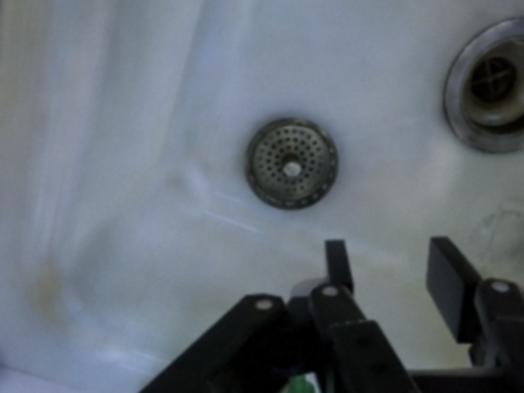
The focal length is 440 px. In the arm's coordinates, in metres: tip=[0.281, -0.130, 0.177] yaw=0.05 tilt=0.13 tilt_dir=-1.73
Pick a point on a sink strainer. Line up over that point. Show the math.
Sink strainer: at (295, 159)
Spot straight below the gripper: (346, 106)
Gap right in the image ≈ -0.046 m
Gap up in the image ≈ -0.043 m
Image right, in the arm's axes = (cos(yaw), sin(yaw)) = (cos(0.05), sin(0.05)) = (0.999, 0.050)
Image up, in the arm's axes = (-sin(yaw), cos(yaw)) = (-0.050, 0.999)
Move = gap right * image right + gap up * image up = -0.046 * (0.999, 0.050) + (-0.043) * (-0.050, 0.999) = (-0.044, -0.045) m
New position = tip + move = (0.281, -0.130) + (-0.044, -0.045) = (0.237, -0.175) m
Length of the move = sqrt((-0.044)^2 + (-0.045)^2) = 0.063 m
Lined up before the move (within 0.02 m)? 0.063 >= 0.02, so no
